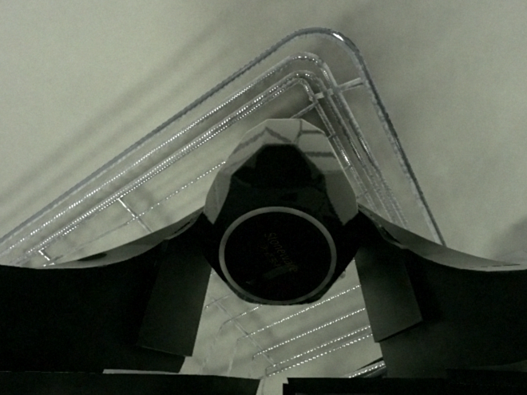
line length the clear dish rack near [149, 173] to the black mug near [276, 213]	135 millimeters
the black mug near [276, 213] width, estimated	71 millimeters
the black mug near [276, 213] vs the clear dish rack near [149, 173] nearer	the black mug
